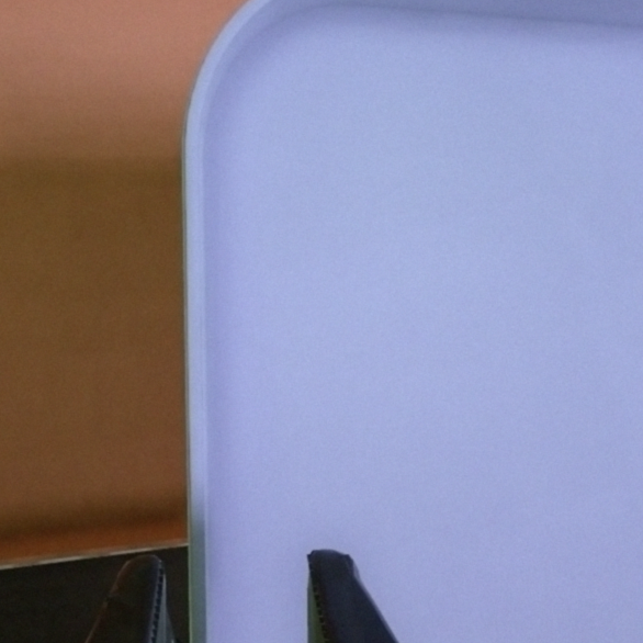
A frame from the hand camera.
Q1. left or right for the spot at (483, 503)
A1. Right.

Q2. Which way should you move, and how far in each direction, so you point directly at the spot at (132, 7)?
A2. 3.0 cm left, then 2.7 cm up.

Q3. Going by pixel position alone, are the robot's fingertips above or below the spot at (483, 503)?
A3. Below.

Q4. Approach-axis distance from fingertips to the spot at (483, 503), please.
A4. About 3.5 cm.

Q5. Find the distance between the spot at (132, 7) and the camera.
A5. About 27.0 cm.

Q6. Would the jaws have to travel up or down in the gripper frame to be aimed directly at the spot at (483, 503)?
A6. Down.

